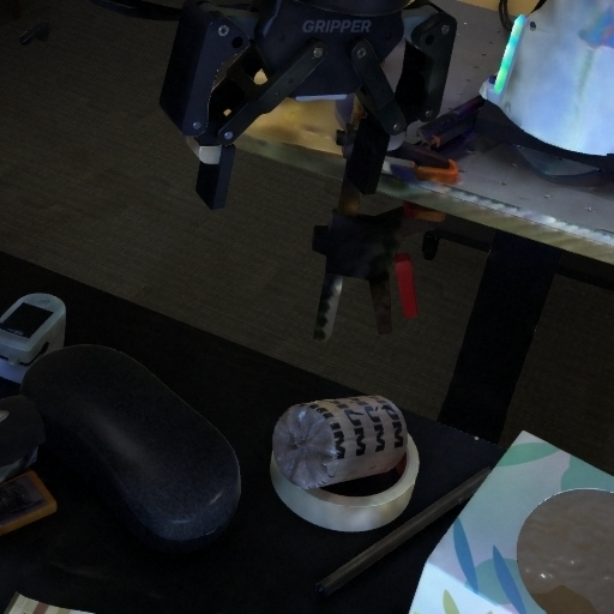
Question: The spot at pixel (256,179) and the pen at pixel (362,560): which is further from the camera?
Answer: the spot at pixel (256,179)

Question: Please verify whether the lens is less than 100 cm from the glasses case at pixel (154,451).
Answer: yes

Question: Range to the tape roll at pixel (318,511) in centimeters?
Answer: 61.0 cm

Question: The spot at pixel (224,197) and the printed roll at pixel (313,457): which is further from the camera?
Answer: the printed roll at pixel (313,457)

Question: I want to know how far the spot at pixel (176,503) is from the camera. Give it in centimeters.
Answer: 56.4 cm

